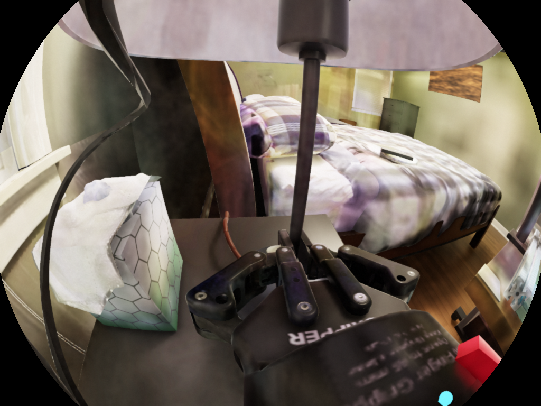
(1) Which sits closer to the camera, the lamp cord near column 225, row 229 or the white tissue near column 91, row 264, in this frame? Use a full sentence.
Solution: Comparing the lamp cord near column 225, row 229 and the white tissue near column 91, row 264, the smaller distance from the camera belongs to the white tissue.
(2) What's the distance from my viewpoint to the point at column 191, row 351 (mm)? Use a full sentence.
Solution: The point at column 191, row 351 is at a depth of 145 mm.
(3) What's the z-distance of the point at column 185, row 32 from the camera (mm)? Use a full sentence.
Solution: From the lens, the point at column 185, row 32 is about 120 mm away.
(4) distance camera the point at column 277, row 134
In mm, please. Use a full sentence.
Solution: The distance between the lens and the point at column 277, row 134 is 632 mm.
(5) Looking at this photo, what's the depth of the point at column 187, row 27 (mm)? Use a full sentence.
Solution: The point at column 187, row 27 has a depth from the camera of 117 mm.
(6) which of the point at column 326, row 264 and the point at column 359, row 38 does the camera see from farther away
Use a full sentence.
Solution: Comparing how far the point at column 326, row 264 and the point at column 359, row 38 are from the camera, the farther is the point at column 359, row 38.
